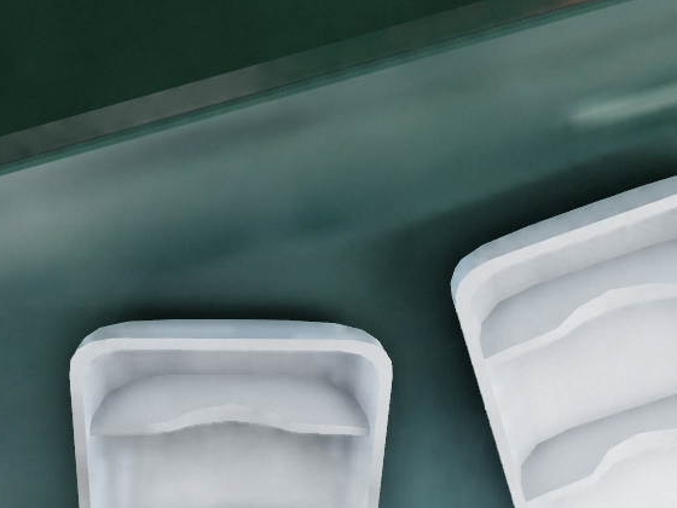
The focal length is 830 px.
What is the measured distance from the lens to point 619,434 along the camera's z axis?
13.0 centimetres

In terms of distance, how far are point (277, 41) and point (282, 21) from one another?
0.020 m

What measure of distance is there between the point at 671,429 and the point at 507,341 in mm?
32

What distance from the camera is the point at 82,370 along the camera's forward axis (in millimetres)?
106

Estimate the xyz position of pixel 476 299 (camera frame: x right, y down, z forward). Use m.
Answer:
(0.019, 0.006, 0.119)

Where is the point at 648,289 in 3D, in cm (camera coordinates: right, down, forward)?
(4.2, 0.5, 11.9)

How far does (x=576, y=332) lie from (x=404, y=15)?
0.753 m

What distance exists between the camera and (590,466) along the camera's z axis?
128 mm

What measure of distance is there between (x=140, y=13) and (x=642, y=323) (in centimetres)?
75.5

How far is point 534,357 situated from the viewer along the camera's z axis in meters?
0.127

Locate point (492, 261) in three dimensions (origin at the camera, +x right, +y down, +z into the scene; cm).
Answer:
(1.9, 0.1, 10.9)

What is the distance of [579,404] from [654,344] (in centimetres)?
1.4

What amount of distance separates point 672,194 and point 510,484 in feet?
0.150

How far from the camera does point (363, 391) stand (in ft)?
0.391

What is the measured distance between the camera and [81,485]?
113 mm

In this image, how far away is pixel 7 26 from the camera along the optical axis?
790 millimetres

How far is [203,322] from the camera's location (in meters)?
0.113

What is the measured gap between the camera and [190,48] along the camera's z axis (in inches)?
32.35
